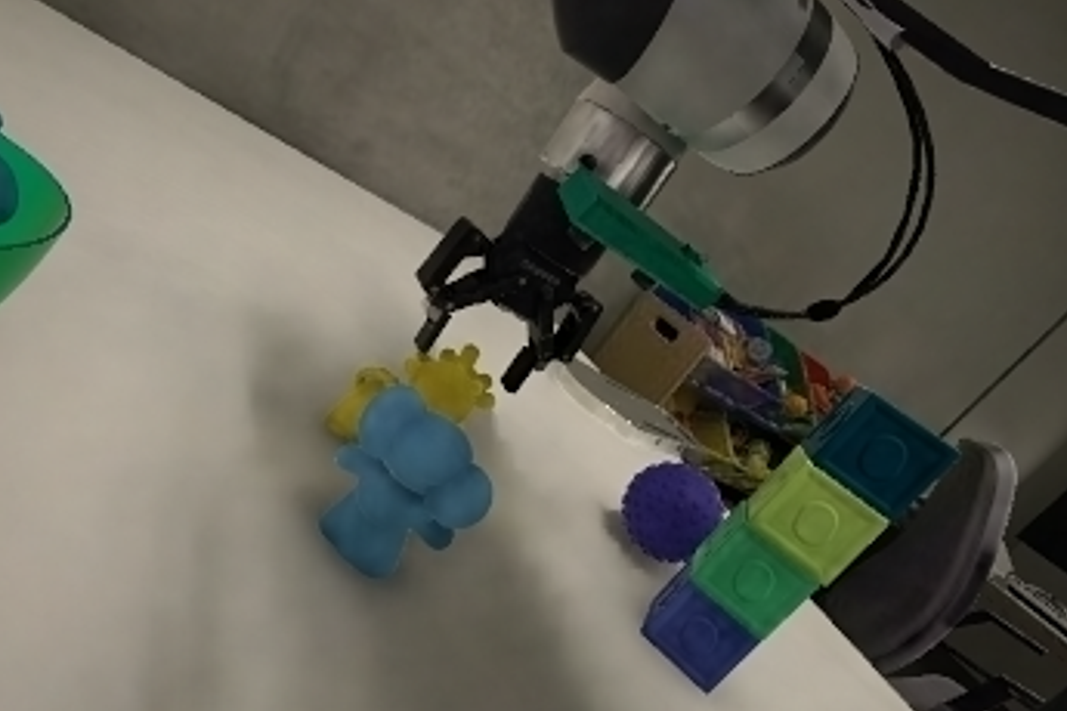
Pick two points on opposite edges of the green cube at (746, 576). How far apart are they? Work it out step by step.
Physical size ≈ 5.2 cm
Edge pixels: (718, 605), (776, 547)
Apparent size = √((776 − 718)² + (605 − 547)²) = 82 px
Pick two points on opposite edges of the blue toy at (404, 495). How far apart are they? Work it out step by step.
Physical size ≈ 7.2 cm
Edge pixels: (351, 442), (451, 542)
Apparent size = √((451 − 351)² + (542 − 442)²) = 141 px
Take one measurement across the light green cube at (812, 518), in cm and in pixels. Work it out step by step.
Physical size ≈ 5.2 cm
Edge pixels: (784, 553), (840, 485)
Apparent size = √((840 − 784)² + (553 − 485)²) = 88 px
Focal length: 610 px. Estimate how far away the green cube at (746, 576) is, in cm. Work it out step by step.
Depth = focal length × physical size ÷ apparent size = 610 × 5.2 ÷ 82 = 38.7 cm
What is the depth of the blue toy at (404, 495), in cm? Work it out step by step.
Depth = focal length × physical size ÷ apparent size = 610 × 7.2 ÷ 141 = 31.1 cm
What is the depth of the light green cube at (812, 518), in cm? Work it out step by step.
Depth = focal length × physical size ÷ apparent size = 610 × 5.2 ÷ 88 = 36.0 cm
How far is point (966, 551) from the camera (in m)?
1.44
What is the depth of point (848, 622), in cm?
159.9
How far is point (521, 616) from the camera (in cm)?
34.8
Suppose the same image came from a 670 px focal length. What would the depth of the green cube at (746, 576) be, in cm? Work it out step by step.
Depth = focal length × physical size ÷ apparent size = 670 × 5.2 ÷ 82 = 42.5 cm
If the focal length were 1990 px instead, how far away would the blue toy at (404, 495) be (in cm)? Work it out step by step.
Depth = focal length × physical size ÷ apparent size = 1990 × 7.2 ÷ 141 = 101.6 cm
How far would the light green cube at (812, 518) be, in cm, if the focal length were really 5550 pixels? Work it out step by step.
Depth = focal length × physical size ÷ apparent size = 5550 × 5.2 ÷ 88 = 328.0 cm
